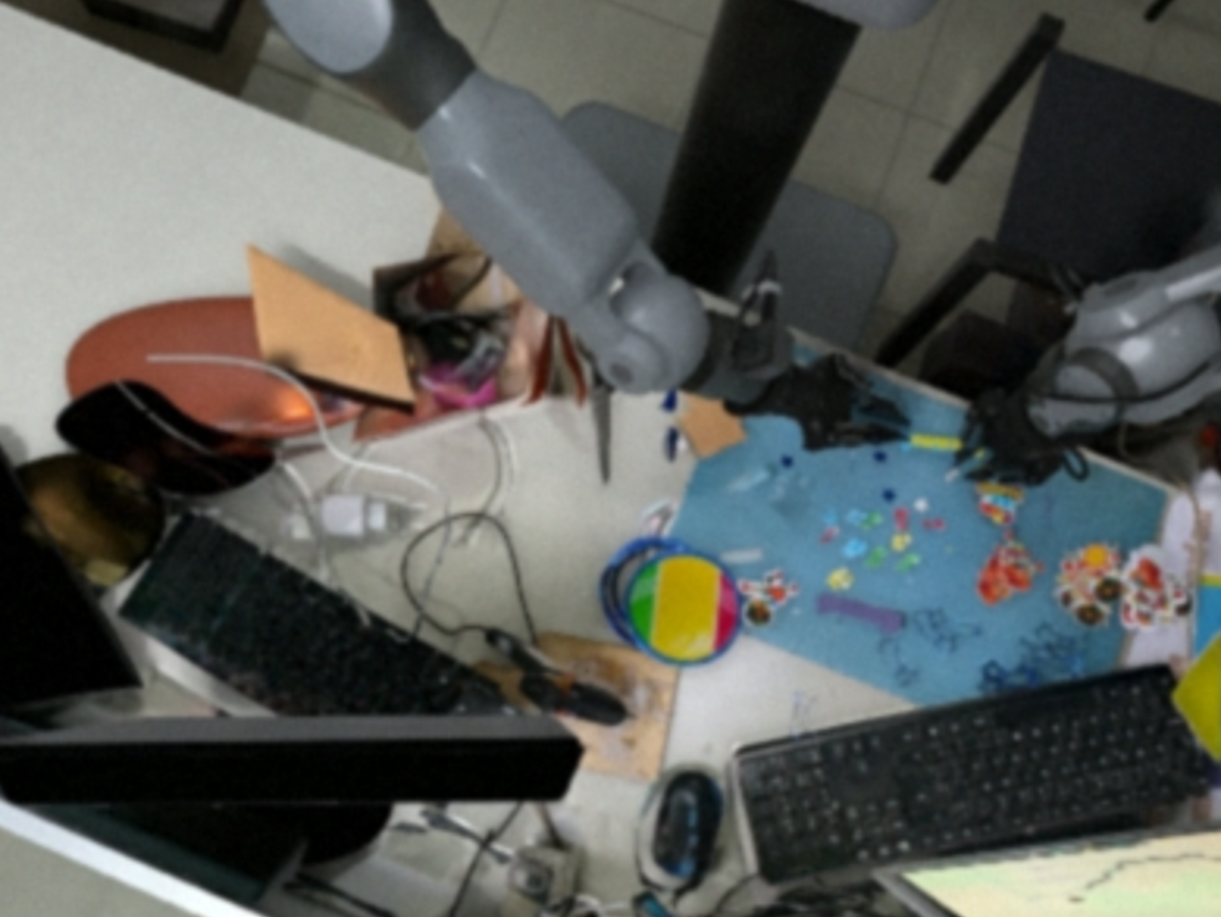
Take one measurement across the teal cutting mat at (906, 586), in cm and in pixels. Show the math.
Actual size ≈ 24.8 cm
Edge pixels: (892, 693), (926, 450)
Size in the image = √((926 − 892)² + (693 − 450)²) = 245 px
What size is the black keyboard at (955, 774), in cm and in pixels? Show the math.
Actual size ≈ 42.8 cm
Edge pixels: (748, 816), (1189, 727)
Size in the image = √((1189 − 748)² + (816 − 727)²) = 450 px
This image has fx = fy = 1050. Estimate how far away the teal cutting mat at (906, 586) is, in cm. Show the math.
Depth = focal length × actual size / size in the image = 1050 × 24.8 / 245 = 106.3 cm
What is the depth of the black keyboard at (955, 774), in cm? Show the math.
Depth = focal length × actual size / size in the image = 1050 × 42.8 / 450 = 99.9 cm
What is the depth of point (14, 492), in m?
0.979
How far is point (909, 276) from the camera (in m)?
1.897
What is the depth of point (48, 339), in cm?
105.3
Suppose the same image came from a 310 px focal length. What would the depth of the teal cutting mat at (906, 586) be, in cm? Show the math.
Depth = focal length × actual size / size in the image = 310 × 24.8 / 245 = 31.4 cm
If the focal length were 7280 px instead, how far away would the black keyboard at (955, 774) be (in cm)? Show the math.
Depth = focal length × actual size / size in the image = 7280 × 42.8 / 450 = 692.4 cm
